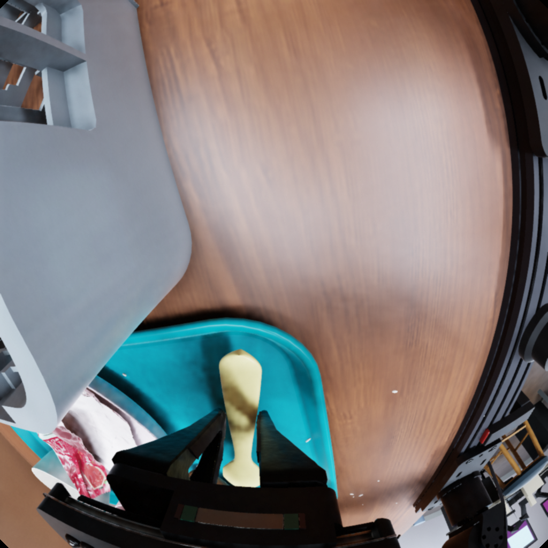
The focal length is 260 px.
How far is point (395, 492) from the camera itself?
25.9 centimetres

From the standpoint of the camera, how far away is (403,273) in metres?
0.140

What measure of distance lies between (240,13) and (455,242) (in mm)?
178

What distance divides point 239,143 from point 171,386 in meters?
0.155

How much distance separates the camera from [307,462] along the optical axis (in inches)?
2.73

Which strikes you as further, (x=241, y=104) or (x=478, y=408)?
(x=478, y=408)

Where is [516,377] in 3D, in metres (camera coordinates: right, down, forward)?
(0.226, 0.096, 0.157)

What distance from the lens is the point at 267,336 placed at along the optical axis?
127mm

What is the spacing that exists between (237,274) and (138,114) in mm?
93

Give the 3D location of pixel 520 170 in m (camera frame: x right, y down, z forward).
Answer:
(0.162, -0.068, 0.109)

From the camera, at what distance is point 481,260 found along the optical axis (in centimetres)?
13.8

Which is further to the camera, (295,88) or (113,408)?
(113,408)

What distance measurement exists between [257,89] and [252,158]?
36 mm

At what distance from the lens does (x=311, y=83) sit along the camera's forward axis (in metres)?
0.104

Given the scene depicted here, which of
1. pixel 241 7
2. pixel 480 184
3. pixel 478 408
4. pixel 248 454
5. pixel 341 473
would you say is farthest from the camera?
pixel 341 473

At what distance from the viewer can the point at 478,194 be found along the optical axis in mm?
123

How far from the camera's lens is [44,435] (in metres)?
0.140
